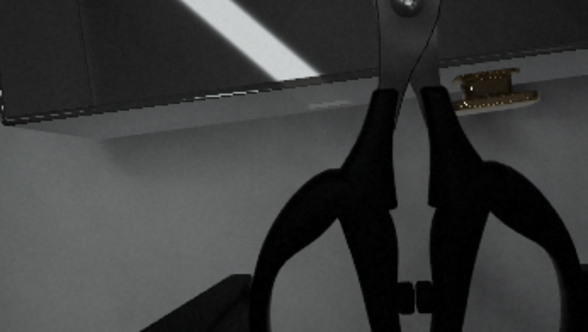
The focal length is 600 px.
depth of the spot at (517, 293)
260 mm
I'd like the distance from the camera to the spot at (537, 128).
261 mm
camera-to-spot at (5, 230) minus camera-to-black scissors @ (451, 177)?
186 mm
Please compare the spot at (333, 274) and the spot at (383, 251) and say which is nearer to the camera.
The spot at (383, 251)
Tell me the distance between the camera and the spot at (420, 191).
265 mm
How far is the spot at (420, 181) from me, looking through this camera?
265 mm
